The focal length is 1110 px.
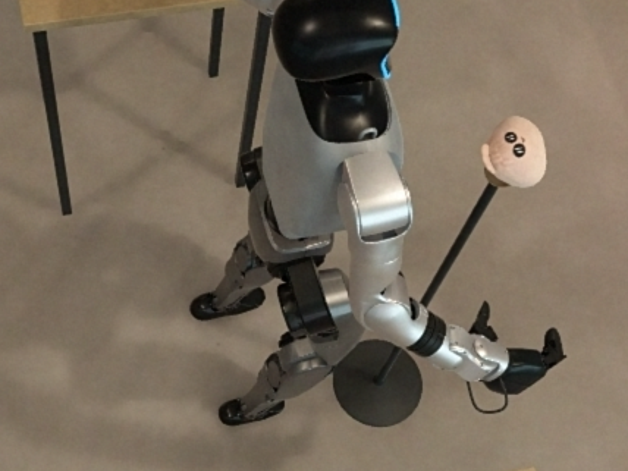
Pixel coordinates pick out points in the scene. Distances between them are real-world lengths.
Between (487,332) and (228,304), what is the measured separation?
82.3 centimetres

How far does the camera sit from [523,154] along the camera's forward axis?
1.44 meters

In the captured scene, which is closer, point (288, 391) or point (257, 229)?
point (257, 229)

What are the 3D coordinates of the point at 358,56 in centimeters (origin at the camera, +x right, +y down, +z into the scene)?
(4.8, -19.2, 118.7)

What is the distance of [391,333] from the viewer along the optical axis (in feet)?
4.75

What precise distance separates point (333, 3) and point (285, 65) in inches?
3.44

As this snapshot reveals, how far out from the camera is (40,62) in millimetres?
1872

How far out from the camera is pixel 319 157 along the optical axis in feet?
4.35

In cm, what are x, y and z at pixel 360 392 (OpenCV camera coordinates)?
(9.6, 32.6, 230.5)

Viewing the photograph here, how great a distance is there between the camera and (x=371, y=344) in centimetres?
235.9

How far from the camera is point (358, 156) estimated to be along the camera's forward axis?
4.264ft

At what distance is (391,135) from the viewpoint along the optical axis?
133.7 centimetres

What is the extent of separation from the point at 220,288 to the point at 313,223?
34.07 inches

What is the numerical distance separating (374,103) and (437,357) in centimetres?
37.5

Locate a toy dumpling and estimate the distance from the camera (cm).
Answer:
(526,162), 143.9 cm

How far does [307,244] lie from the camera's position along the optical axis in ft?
5.41
